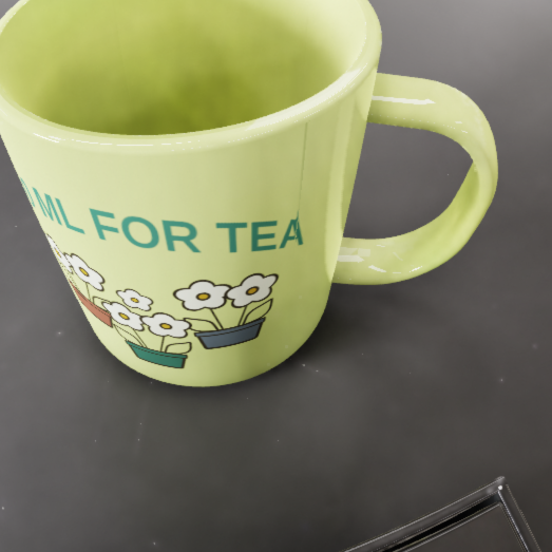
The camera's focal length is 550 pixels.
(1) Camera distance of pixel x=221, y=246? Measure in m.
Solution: roughly 0.102 m
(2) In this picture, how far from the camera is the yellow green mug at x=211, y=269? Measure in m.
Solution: roughly 0.108 m
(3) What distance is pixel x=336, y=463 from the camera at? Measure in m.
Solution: roughly 0.148 m
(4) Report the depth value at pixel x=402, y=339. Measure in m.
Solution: roughly 0.171 m
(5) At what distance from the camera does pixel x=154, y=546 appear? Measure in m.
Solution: roughly 0.133 m
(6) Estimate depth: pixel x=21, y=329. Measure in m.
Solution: roughly 0.167 m
